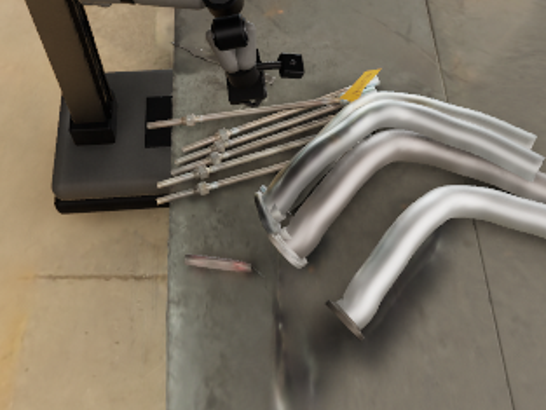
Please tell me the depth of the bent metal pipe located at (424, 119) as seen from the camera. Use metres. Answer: The camera is separated from the bent metal pipe located at (424, 119) by 1.42 m.
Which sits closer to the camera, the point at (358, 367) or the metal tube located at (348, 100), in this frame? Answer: Looking at the point at (358, 367) and the metal tube located at (348, 100), what sits nearer the lens is the point at (358, 367).
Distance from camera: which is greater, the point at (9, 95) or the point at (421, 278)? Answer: Comparing the point at (421, 278) and the point at (9, 95), the more distant object is the point at (9, 95).
